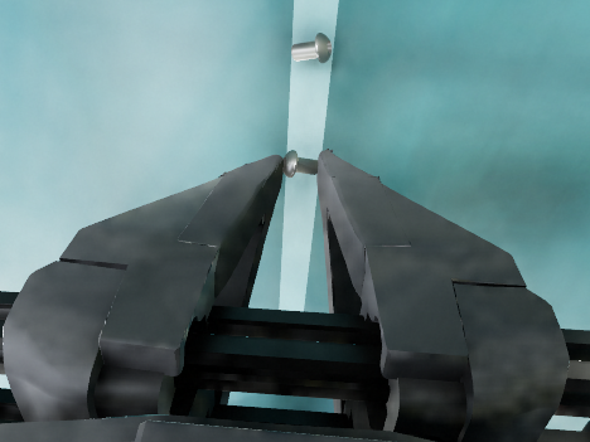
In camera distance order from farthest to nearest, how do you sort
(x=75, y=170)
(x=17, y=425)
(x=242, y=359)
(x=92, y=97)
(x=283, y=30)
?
(x=75, y=170) → (x=92, y=97) → (x=283, y=30) → (x=242, y=359) → (x=17, y=425)

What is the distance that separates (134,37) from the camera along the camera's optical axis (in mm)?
145

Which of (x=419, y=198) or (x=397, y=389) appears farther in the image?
(x=419, y=198)

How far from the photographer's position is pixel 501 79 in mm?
152

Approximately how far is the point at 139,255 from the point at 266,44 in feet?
0.28

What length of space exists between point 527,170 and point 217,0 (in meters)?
0.12

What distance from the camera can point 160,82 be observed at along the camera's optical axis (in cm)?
15.7

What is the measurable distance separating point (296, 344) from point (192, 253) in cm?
2.2

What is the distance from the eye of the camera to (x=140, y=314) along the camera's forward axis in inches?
2.99

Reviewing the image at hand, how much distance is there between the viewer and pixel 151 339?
73 mm

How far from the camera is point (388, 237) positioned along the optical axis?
9.3 centimetres

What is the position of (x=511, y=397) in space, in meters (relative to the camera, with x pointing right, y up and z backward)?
(0.029, -0.023, -0.074)

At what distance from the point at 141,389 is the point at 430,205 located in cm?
14.3

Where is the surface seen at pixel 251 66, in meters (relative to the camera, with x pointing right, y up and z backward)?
(-0.013, 0.046, -0.152)

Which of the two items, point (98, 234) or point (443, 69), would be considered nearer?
point (98, 234)

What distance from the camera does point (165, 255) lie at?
8.5 cm

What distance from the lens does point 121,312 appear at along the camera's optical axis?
0.249 ft
